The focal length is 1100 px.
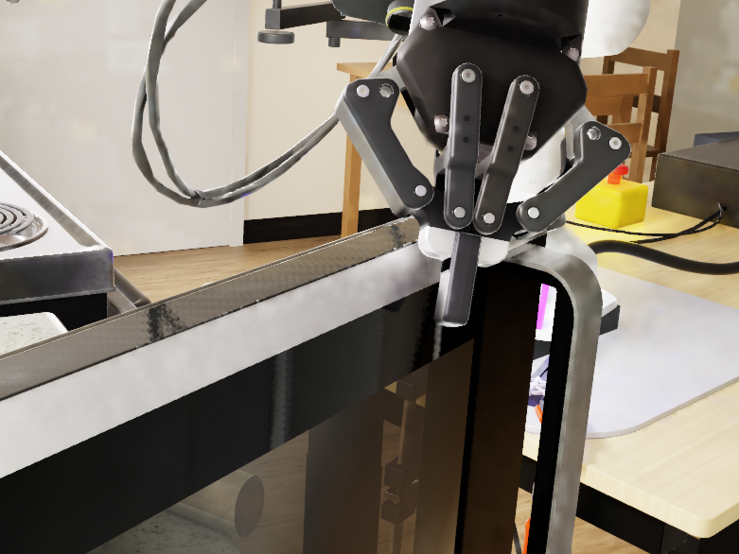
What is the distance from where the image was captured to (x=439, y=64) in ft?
1.510

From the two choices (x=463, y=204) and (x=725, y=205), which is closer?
(x=463, y=204)

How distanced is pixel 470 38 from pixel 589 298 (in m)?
0.151

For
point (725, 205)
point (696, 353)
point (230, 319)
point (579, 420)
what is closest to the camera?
point (230, 319)

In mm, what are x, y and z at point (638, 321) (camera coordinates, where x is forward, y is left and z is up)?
(1273, -309, -52)

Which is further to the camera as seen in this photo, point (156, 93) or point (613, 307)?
point (613, 307)

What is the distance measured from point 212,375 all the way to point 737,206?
147.8 centimetres

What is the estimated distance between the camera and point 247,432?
389 mm

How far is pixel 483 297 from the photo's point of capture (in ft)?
1.733

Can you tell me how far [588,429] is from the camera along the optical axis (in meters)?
0.998

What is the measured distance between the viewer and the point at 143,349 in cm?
34.2

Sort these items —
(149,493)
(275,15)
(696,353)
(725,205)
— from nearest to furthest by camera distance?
(149,493)
(696,353)
(275,15)
(725,205)

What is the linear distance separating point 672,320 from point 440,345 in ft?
2.778

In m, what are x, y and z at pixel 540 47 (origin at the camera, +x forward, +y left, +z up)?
(0.468, -0.073, 0.098)

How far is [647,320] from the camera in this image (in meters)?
1.281

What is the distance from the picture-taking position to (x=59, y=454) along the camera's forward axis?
314 mm

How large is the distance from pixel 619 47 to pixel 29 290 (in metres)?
0.641

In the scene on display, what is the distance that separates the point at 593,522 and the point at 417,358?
0.561m

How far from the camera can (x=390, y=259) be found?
456 millimetres

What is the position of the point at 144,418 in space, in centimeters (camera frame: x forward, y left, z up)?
(34.1, 7.0, -4.4)

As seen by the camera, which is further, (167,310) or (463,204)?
(463,204)

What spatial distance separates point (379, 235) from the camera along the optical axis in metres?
0.480

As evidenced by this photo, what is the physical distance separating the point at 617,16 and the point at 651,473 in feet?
1.313
